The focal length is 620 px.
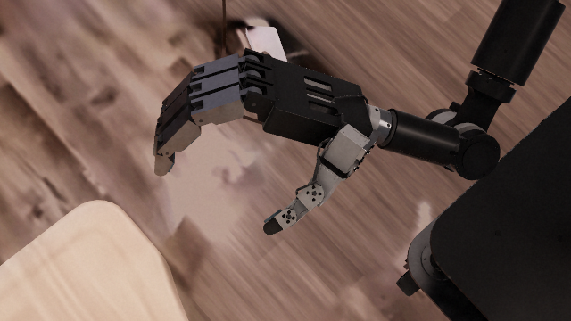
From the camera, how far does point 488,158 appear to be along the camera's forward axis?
0.78 metres

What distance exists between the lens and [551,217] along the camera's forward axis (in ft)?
4.10

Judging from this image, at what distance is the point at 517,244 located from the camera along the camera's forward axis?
1.22 meters

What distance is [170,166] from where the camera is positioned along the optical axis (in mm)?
695

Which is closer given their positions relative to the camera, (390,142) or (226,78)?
(226,78)

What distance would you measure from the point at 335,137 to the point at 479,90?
233 millimetres

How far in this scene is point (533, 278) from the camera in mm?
1201

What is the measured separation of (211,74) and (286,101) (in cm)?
9.5

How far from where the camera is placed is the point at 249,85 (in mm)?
657

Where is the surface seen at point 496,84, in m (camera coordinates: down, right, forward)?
(-0.094, 0.259, 0.764)

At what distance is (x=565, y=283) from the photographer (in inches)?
47.34

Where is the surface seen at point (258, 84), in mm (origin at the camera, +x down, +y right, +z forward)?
(-81, -29, 659)

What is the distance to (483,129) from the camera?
31.26 inches

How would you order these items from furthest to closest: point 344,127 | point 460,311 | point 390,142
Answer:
point 460,311, point 390,142, point 344,127

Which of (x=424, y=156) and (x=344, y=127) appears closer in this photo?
(x=344, y=127)

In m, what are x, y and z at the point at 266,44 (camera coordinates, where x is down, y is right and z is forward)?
(-0.329, -0.054, 1.757)

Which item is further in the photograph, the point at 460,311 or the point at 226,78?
the point at 460,311

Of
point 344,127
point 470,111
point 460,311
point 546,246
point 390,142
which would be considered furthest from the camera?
point 460,311

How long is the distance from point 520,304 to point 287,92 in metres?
0.76

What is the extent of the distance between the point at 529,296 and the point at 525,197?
0.653 feet

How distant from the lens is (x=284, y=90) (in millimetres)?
679

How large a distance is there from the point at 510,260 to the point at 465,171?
1.689 feet
